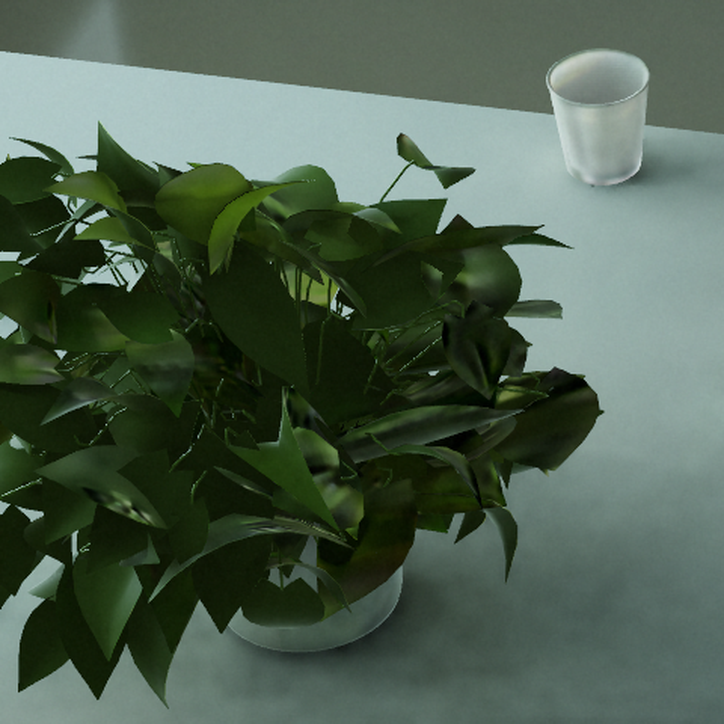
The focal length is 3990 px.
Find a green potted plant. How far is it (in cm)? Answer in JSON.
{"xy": [156, 462], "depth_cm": 253.2}
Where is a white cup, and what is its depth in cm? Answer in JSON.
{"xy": [592, 134], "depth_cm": 313.5}
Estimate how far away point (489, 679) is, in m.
2.72
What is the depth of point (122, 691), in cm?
272.8
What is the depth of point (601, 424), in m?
2.93
